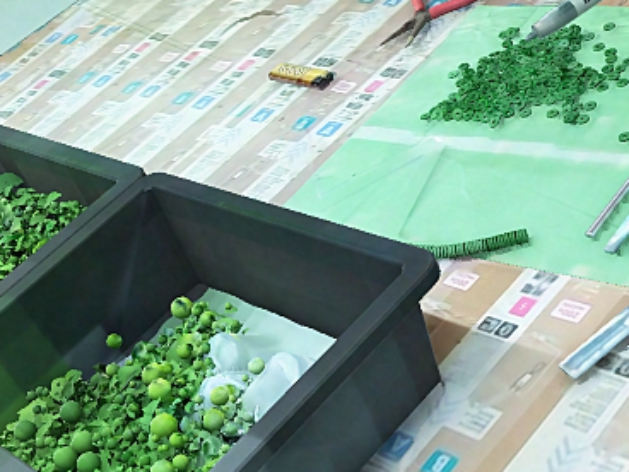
Input: Give me the depth of the yellow lighter near (305, 77).
Output: 119.6 cm.
Input: The dark grey bin near (330, 424) — depth?
Output: 74.5 cm.
Input: I'd like the distance from the camera to the surface at (339, 250).
Output: 80.5 cm.
Input: Next, the distance between the surface at (339, 250) and the dark grey bin near (330, 424).
Output: 11.7 cm.
Input: Report the point-to-point distance between the surface at (158, 351) and the yellow lighter near (305, 77).
Output: 38.9 cm.
Input: From the camera's viewpoint, is the surface at (257, 72) closer in than the surface at (258, 368)? (yes/no)
Output: No.
Input: camera distance: the surface at (16, 72) less than the surface at (332, 122)? (yes/no)
Output: No.
Input: how far away is the surface at (457, 233) from the camera in this shot
Output: 92.4 cm.
